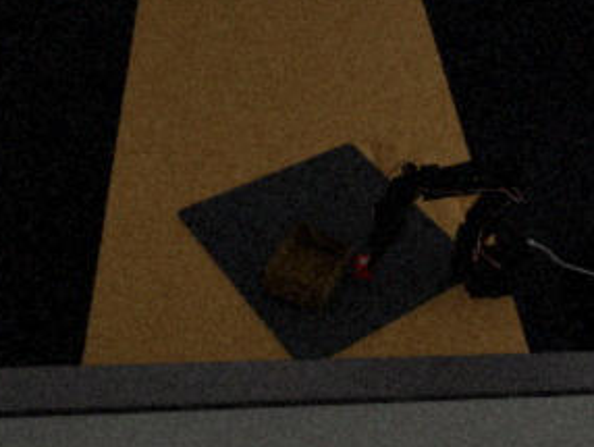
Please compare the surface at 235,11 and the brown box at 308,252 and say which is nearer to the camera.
the brown box at 308,252
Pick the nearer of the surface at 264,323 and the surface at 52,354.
the surface at 264,323
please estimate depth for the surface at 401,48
179 cm
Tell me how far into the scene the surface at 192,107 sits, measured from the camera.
157 cm
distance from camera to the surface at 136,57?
167 cm
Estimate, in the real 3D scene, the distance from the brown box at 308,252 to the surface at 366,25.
76 cm
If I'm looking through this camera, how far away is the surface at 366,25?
184 cm
